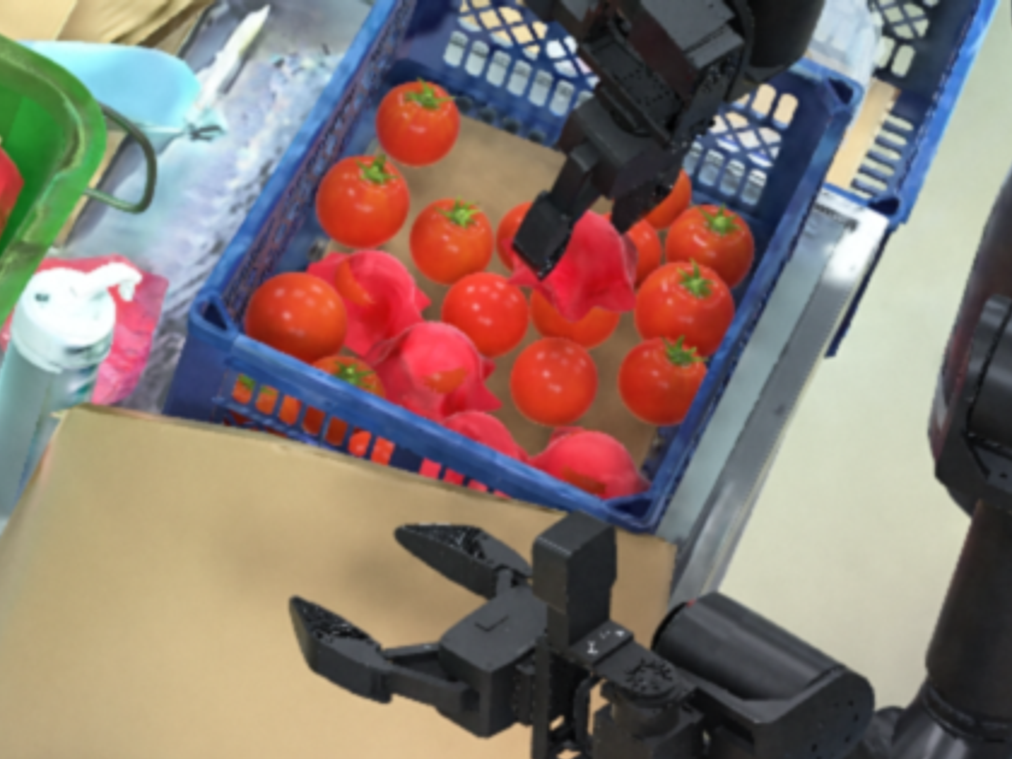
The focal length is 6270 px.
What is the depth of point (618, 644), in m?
3.740
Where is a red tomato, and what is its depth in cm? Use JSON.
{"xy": [459, 234], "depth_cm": 441.7}
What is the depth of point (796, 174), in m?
4.557
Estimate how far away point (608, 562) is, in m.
3.729
